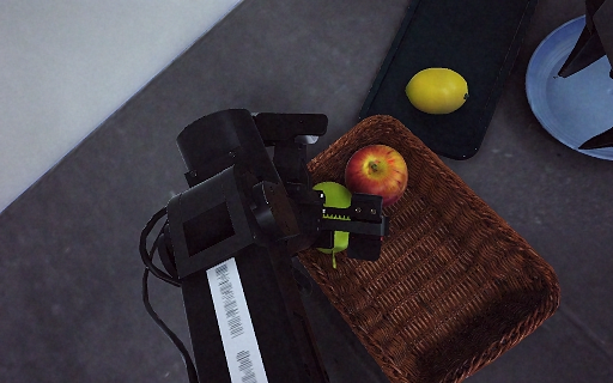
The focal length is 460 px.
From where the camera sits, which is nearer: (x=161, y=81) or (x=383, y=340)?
(x=383, y=340)

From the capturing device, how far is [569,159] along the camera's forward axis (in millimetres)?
547

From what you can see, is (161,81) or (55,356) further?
(161,81)

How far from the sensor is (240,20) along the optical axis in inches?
29.50

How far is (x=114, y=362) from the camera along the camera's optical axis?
62.1 centimetres

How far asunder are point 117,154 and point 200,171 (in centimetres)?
47.4

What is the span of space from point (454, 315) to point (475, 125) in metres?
0.239

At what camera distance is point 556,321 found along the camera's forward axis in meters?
0.499

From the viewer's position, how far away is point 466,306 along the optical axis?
0.512 m

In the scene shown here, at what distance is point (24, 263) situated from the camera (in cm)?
71.2

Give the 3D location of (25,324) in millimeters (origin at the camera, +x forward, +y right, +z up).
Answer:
(677, -413, -196)

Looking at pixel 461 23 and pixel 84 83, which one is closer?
pixel 461 23

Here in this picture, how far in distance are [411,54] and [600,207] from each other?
305mm

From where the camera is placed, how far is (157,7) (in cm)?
68.0

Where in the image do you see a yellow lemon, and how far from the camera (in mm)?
(448, 91), 551 mm

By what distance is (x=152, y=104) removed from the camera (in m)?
0.743

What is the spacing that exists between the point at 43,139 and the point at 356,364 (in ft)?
1.879

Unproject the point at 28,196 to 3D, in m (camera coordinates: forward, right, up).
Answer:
(0.753, -0.455, -0.009)
